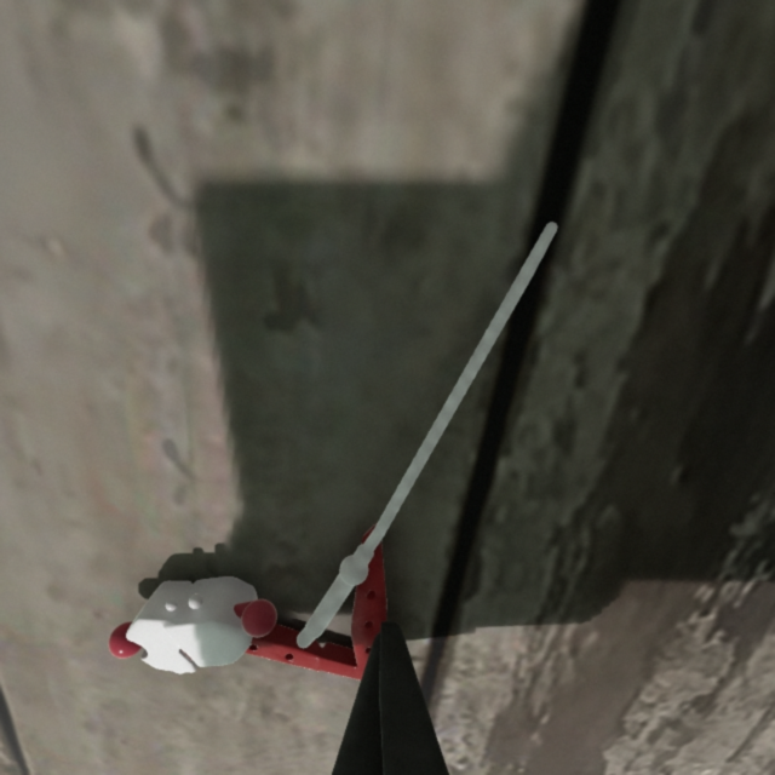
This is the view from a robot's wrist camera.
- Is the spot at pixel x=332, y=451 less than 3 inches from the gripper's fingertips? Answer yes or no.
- Yes
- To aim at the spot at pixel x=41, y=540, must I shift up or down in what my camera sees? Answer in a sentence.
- In image space, the end effector points at the spot at pixel x=41, y=540 after moving up.
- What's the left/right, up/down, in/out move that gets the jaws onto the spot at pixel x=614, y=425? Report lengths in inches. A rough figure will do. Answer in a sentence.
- From the current fingertip position, the spot at pixel x=614, y=425 is reached by moving 1 inch to the right, 2 inches up and 0 inches forward.
